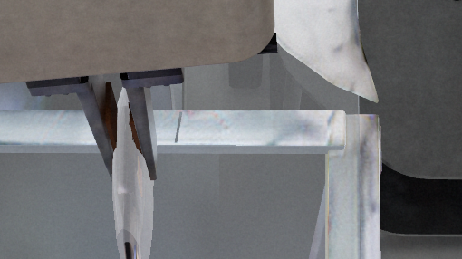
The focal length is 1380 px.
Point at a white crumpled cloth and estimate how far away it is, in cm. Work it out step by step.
Location: (332, 36)
Endpoints: (279, 43), (358, 25)
Size in pixels = √((358 − 279)² + (43 − 25)²) = 81 px
True size ≈ 5.2 cm
Depth = focal length × true size / size in pixels = 1380 × 5.2 / 81 = 88.6 cm
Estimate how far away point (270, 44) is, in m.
0.583
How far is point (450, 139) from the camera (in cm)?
143.9
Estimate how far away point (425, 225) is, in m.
1.629
